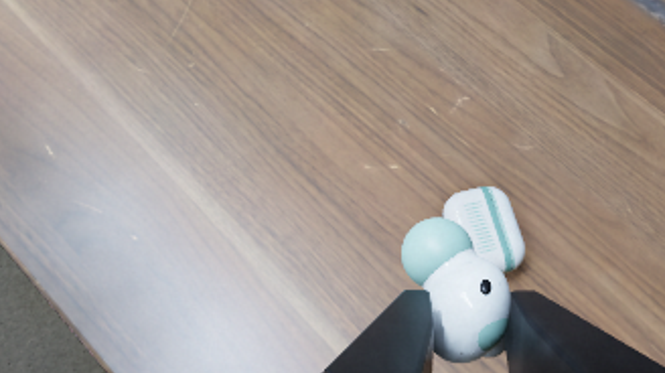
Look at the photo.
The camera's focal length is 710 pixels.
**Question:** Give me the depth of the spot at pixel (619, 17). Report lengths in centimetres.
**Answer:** 53.7 centimeters

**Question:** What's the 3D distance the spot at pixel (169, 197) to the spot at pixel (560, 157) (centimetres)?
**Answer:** 27.1 centimeters

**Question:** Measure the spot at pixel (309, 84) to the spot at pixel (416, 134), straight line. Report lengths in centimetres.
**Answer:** 8.7 centimeters

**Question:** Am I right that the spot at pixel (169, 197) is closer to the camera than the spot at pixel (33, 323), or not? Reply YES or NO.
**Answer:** YES

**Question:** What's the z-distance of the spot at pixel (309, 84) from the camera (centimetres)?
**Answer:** 52.4 centimeters

